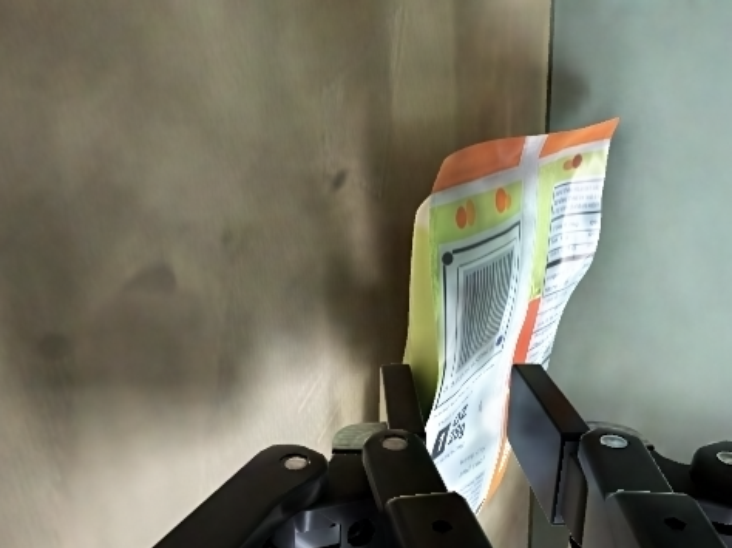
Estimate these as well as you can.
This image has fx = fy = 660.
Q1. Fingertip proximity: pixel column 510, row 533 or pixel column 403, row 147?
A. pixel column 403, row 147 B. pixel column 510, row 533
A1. A

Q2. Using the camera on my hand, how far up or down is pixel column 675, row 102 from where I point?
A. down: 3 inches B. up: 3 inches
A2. B

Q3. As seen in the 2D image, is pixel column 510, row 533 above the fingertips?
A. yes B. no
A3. B

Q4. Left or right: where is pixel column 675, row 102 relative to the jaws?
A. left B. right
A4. B

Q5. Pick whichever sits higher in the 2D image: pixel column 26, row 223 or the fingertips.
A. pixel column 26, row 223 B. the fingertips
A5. A

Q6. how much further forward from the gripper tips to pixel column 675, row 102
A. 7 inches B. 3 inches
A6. B

